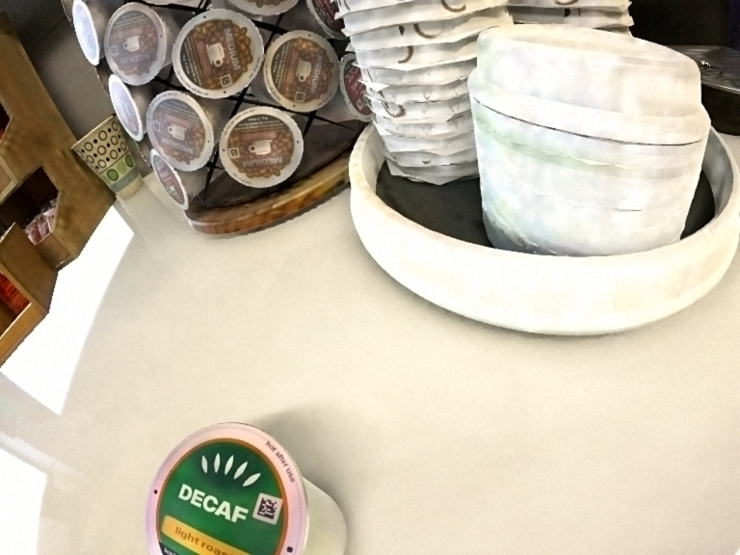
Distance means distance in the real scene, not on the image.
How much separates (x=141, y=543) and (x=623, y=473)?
0.19 metres

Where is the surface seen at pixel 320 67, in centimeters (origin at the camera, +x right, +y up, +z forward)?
(-2.9, 12.4, 18.7)

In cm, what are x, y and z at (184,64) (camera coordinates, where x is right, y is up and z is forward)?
(-9.9, 11.4, 15.1)

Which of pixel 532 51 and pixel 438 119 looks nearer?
pixel 532 51

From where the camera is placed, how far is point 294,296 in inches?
7.11

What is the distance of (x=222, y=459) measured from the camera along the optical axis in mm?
77

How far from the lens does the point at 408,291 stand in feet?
0.53

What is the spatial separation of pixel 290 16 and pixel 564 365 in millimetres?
232

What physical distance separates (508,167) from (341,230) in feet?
0.39

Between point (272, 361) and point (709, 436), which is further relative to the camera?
point (272, 361)

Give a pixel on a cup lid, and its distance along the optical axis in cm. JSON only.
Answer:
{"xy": [623, 72], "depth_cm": 6.4}

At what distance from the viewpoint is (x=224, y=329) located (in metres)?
0.18

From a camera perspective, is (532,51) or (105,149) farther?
(105,149)

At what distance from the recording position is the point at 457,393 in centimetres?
12.0

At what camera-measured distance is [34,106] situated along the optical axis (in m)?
0.30

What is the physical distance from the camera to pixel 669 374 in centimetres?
9.4

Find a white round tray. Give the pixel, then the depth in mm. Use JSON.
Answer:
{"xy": [422, 241], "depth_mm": 127}

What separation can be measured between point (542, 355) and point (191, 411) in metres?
0.15

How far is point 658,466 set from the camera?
76 millimetres
